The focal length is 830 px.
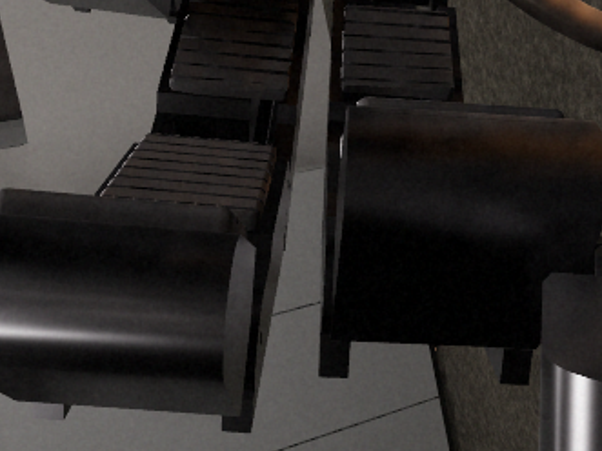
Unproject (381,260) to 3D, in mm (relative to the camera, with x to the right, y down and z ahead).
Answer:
(7, 3, 76)

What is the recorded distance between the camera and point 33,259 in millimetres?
67

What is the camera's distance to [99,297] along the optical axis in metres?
0.066

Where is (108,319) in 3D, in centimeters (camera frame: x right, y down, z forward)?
(-1.5, 0.7, 6.6)

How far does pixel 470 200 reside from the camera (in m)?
0.070

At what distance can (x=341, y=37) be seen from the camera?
0.159 m

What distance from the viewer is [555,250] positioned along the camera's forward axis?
2.87 inches

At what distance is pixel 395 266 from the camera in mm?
76

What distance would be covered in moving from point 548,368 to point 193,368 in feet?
0.100

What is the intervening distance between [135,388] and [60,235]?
0.052 ft

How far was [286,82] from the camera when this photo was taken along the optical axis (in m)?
0.147

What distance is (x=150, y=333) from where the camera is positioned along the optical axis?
0.066 meters

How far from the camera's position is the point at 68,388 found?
7.8 cm

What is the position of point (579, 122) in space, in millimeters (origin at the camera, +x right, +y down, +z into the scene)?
(25, -9, 73)
